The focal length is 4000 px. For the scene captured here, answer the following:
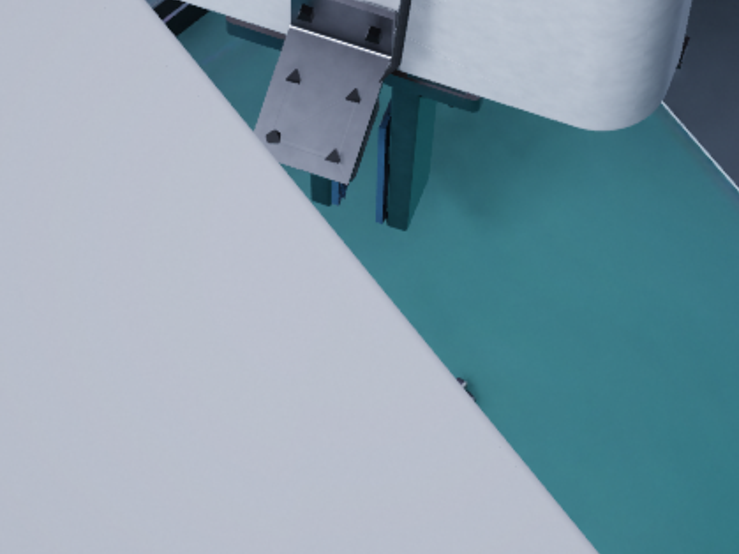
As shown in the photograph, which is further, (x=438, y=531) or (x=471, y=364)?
(x=471, y=364)

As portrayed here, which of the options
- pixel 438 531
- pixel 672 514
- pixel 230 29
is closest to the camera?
pixel 438 531

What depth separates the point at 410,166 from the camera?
1.082m

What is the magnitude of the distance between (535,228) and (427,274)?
1.38 inches

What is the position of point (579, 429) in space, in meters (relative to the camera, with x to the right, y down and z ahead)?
(0.059, 0.043, 1.134)

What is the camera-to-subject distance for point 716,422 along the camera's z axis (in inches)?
44.70

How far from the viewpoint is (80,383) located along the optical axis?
56.0 centimetres

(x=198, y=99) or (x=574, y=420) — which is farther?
(x=574, y=420)

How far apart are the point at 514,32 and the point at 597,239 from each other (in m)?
0.193

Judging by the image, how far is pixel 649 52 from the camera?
0.977 metres

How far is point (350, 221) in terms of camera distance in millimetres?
1164

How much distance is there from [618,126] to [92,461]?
0.467m

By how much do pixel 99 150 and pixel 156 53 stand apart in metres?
0.018

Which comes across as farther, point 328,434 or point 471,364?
point 471,364

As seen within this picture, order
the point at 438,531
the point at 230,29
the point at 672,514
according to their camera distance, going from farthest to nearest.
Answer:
the point at 672,514 → the point at 230,29 → the point at 438,531

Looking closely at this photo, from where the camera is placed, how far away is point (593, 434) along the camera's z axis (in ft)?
3.717

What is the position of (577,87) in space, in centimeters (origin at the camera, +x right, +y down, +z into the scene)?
(5.2, -4.7, 99.1)

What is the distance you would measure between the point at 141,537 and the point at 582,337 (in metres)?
0.606

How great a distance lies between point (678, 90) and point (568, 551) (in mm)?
1464

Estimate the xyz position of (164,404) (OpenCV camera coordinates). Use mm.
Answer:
(-29, 18, 558)

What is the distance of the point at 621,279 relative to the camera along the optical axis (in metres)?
1.157

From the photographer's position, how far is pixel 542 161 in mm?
1175

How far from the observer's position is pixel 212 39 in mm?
1193
